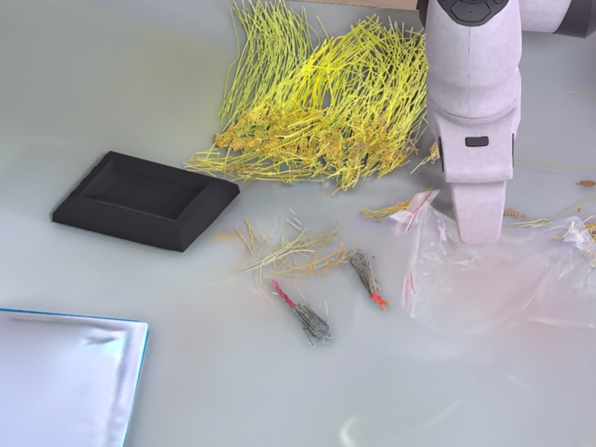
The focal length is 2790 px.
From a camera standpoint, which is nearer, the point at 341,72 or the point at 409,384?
the point at 409,384

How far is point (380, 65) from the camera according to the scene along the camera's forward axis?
2.855m

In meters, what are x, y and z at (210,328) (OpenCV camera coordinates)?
(-0.083, 0.100, 2.645)

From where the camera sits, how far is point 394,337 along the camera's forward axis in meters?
2.629

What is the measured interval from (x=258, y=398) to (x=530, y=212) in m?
0.341

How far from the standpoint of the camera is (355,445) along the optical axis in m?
2.551

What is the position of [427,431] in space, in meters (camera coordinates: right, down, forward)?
(0.119, 0.190, 2.558)

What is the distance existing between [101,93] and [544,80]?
0.450 m

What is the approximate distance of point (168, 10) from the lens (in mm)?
2918

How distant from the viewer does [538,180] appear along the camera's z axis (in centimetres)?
274.6

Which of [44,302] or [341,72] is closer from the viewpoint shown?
[44,302]

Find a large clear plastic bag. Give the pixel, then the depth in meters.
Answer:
(514, 274), 2.649 meters

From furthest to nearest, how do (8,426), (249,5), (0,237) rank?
(249,5), (0,237), (8,426)

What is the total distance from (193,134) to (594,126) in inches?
15.78

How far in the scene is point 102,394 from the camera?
257.1 centimetres

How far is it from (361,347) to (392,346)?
0.029 metres

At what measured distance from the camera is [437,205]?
2731 mm

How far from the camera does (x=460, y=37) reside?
2486 mm
